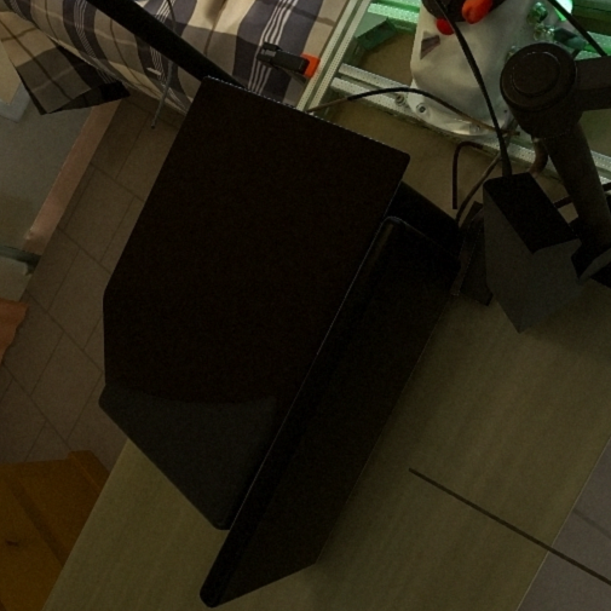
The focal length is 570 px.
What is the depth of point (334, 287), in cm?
57.2
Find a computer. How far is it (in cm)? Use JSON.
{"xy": [272, 209], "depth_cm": 61.1}
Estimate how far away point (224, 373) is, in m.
0.635
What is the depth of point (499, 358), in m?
0.663
